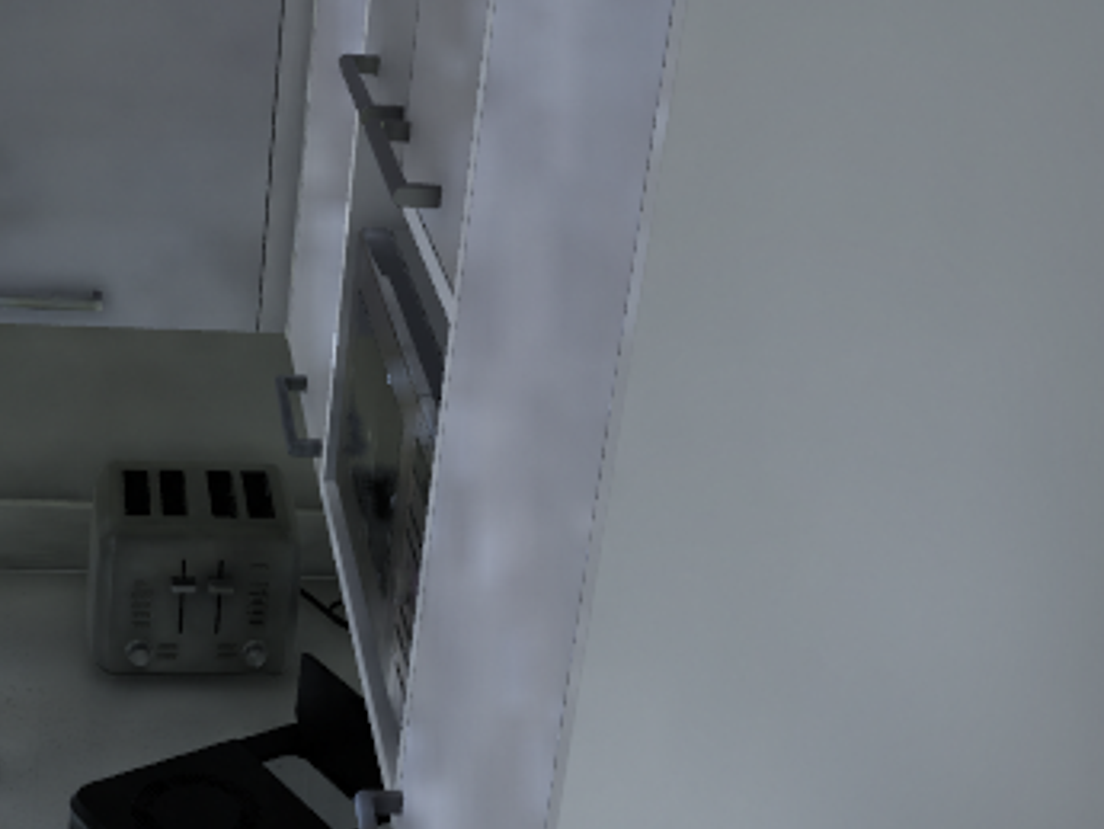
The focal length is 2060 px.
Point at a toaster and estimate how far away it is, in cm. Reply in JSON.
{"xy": [216, 523], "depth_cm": 262.4}
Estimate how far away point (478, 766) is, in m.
1.236
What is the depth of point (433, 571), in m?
1.411
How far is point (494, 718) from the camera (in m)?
1.196
